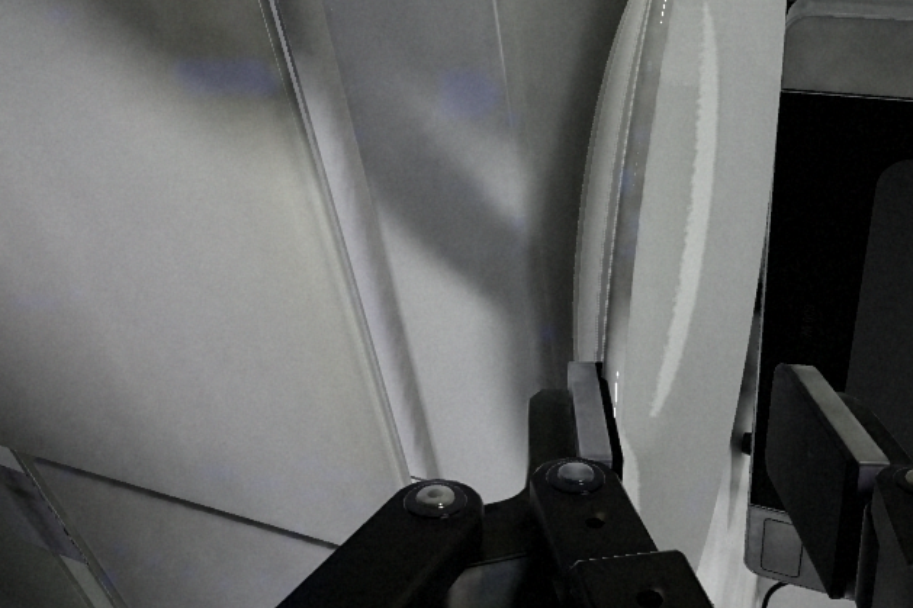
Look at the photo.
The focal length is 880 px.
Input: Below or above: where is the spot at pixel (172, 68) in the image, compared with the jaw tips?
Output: Above.
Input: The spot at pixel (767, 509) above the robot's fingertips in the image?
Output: No.
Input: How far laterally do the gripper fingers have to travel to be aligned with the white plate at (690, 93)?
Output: Right 2.2 centimeters.
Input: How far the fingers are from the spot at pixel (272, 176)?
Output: 9.9 centimeters.
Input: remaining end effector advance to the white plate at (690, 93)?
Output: 11.5 centimeters.
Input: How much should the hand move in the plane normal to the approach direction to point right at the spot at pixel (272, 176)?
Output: Left 8.4 centimeters, up 3.5 centimeters.
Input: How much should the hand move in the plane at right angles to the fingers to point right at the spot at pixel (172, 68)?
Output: Left 10.2 centimeters, up 5.9 centimeters.
